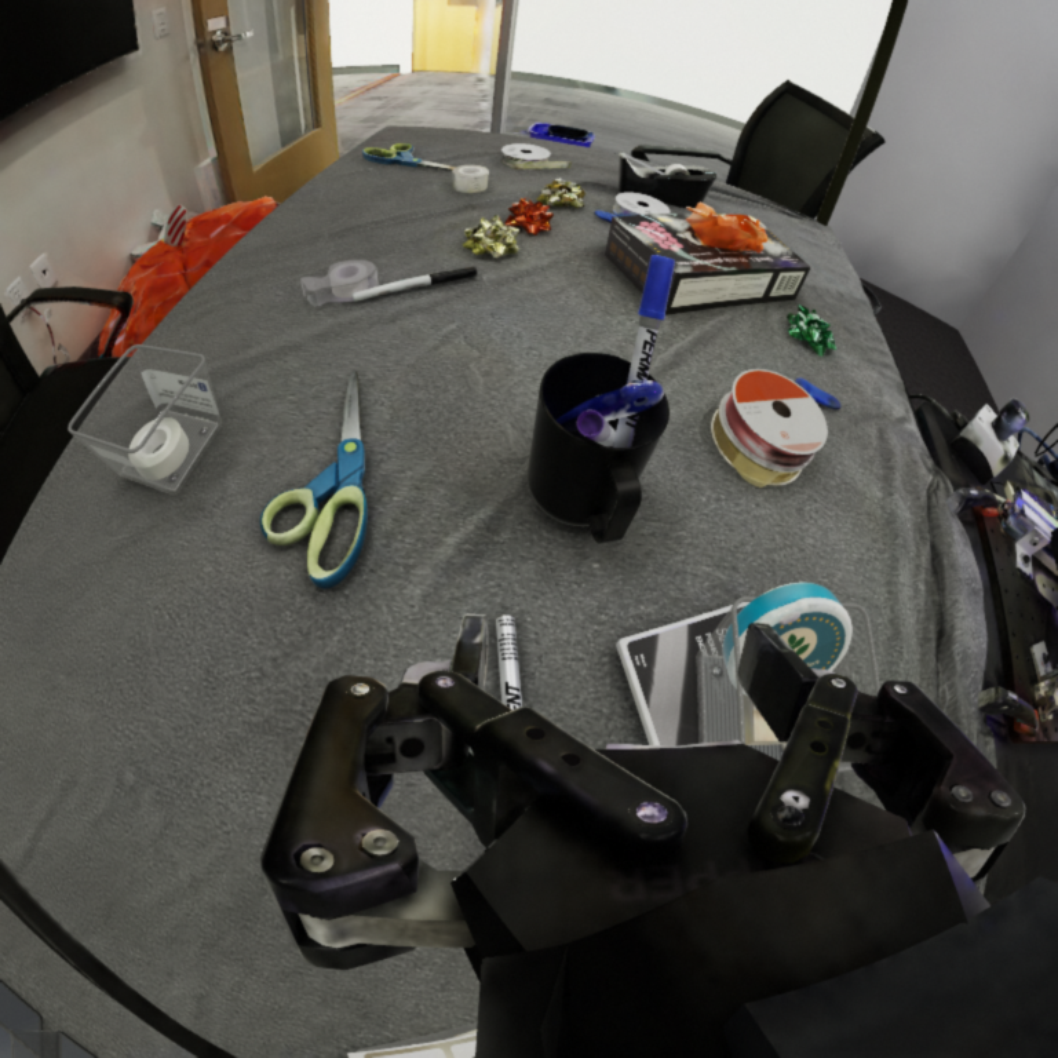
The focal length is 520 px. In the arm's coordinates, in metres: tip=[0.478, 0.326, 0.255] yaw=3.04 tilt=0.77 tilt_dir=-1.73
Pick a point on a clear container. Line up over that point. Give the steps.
Clear container: at (134, 380)
Where the gripper would land: (549, 710)
Offset right in the picture ≈ -0.378 m
Offset up in the picture ≈ 0.215 m
Picture right, in the arm's axes = (cos(yaw), sin(yaw)) = (cos(3.04), sin(3.04)) = (-0.995, 0.101)
Picture up, in the arm's axes = (-sin(yaw), cos(yaw)) = (-0.101, -0.995)
Move = offset right × picture right + offset up × picture up = -0.378 × (-0.995, 0.101) + 0.215 × (-0.101, -0.995) = (0.354, -0.252) m
New position = tip + move = (0.478, 0.326) + (0.354, -0.252) = (0.832, 0.074) m
Length of the move = √(0.354² + (-0.252)²) = 0.435 m
Lined up already (within 0.02 m)? 0.435 ≥ 0.02, so no
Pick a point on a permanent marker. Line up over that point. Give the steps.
Permanent marker: at (642, 345)
Where the gripper would land: (549, 710)
Offset right in the picture ≈ 0.037 m
Offset up in the picture ≈ 0.200 m
Picture right, in the arm's axes = (cos(yaw), sin(yaw)) = (cos(3.04), sin(3.04)) = (-0.995, 0.101)
Picture up, in the arm's axes = (-sin(yaw), cos(yaw)) = (-0.101, -0.995)
Move = offset right × picture right + offset up × picture up = 0.037 × (-0.995, 0.101) + 0.200 × (-0.101, -0.995) = (-0.057, -0.195) m
New position = tip + move = (0.478, 0.326) + (-0.057, -0.195) = (0.421, 0.131) m
Length of the move = √((-0.057)² + (-0.195)²) = 0.203 m
Lined up already (within 0.02 m)? 0.203 ≥ 0.02, so no
